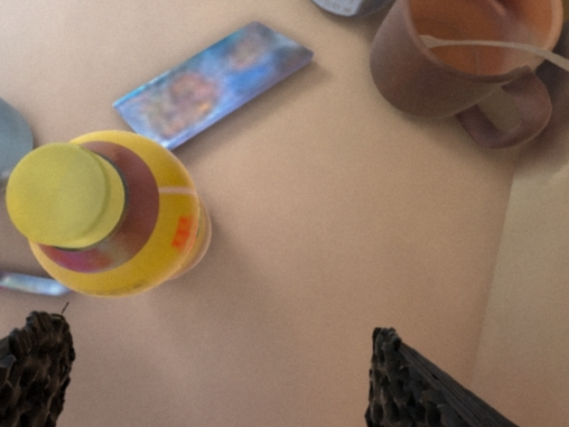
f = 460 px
Is the flat blue box inside 4 in of the manipulator's finger tips? (Y/N)
N
Tool tip moves 1 in along its heading. Still short of the yellow juice bottle @ (166, 230) afterwards? (Y/N)
Y
In the wrist image, what vertical offset does pixel (383, 27) have from the end effector's pointing axis?
1.6 in up
How much lateral travel brings the tool tip in line with the yellow juice bottle @ (166, 230)?
0.9 in left
Give me the side offset to pixel (140, 241), measured from the fingertips.
1.2 in left
Measured only along the gripper's pointing direction, how far away from the fingertips is pixel (383, 27)?
10.1 in
